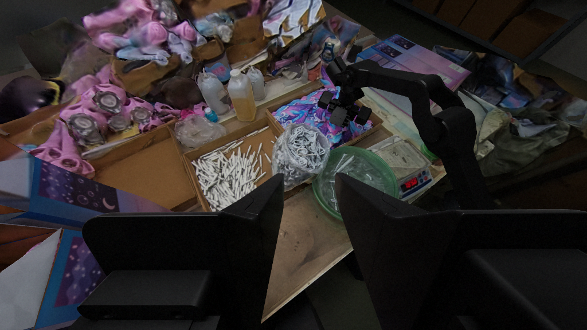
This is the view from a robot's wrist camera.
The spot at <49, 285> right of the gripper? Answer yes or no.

No.

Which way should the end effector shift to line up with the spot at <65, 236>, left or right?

Left.

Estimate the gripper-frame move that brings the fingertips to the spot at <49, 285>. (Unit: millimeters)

Left: 259 millimeters, then down: 133 millimeters, then forward: 21 millimeters.

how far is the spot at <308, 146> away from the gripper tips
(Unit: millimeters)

446 millimeters.

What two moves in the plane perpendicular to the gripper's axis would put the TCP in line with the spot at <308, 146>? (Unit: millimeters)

Right: 33 millimeters, then down: 116 millimeters.

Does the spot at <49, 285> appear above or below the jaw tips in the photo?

Below.

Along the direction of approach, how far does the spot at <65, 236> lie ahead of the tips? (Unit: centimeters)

5.9 centimeters.

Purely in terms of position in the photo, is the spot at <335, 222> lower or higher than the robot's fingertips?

Lower.

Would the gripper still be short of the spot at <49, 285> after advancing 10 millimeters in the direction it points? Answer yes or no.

Yes.

